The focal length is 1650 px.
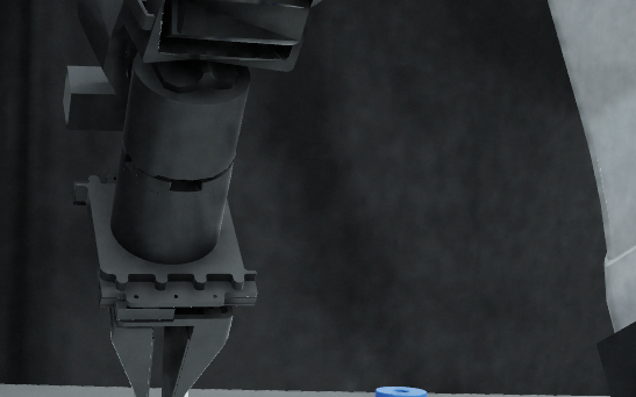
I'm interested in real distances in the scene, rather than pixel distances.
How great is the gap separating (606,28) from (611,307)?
3.37 inches

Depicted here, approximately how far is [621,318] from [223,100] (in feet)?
1.120

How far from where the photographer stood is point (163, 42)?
0.769m

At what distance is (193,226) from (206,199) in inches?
0.70

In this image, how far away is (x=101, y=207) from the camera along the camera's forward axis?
2.835ft

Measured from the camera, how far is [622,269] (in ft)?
1.577

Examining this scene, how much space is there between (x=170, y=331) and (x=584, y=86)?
423 mm

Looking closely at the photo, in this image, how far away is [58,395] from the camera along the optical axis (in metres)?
1.163

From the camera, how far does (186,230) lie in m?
0.827

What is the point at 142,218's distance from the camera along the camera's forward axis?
0.824m

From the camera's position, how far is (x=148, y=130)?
2.598 feet

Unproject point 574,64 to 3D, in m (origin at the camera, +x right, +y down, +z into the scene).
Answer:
(0.080, -0.042, 0.513)

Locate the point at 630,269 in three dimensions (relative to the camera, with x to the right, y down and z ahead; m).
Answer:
(0.091, 0.021, 0.477)

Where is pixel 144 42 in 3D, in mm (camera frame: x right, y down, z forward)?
(-79, -72, 756)

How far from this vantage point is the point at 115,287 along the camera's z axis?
0.827m

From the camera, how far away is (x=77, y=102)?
88.7cm
